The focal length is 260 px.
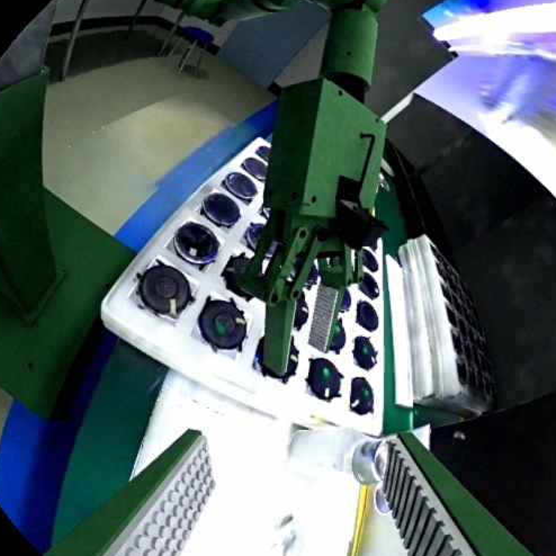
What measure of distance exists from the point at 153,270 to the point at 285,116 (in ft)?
0.556

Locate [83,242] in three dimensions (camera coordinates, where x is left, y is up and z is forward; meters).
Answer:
(0.576, 0.105, 0.628)

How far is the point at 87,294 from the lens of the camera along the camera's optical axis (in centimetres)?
58.0

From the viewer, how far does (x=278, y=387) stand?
24.1 centimetres

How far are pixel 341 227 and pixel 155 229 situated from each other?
1.177 m

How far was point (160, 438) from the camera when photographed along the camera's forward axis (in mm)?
195

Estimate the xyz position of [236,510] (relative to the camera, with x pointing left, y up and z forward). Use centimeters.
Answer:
(5.0, -23.1, 18.9)

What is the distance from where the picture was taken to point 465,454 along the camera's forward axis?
209 millimetres

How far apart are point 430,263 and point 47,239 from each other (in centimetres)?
88.3

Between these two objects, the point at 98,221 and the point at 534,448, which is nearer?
the point at 534,448

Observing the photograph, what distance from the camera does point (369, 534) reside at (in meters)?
0.221

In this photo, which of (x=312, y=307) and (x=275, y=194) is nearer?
(x=275, y=194)

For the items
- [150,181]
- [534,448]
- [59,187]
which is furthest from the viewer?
[150,181]

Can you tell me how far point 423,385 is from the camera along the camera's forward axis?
41.5 centimetres

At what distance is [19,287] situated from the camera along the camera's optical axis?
1.192 feet

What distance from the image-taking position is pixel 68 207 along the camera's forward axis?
0.629 meters

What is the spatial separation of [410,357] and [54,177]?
1.590m
